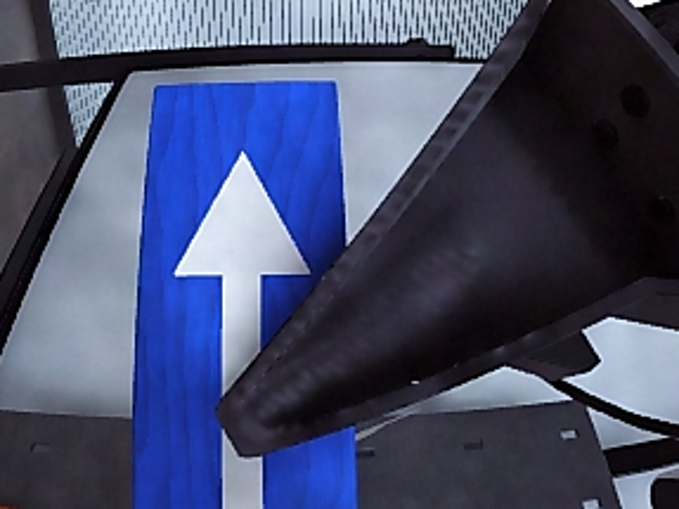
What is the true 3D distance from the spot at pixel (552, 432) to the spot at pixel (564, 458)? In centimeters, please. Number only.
2.0
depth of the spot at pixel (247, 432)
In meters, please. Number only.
0.082
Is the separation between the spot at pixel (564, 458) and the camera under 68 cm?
Yes.
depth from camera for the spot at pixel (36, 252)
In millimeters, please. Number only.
493
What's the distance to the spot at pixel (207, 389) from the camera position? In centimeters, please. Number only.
8.6
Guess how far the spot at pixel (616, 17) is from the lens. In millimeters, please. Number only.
72
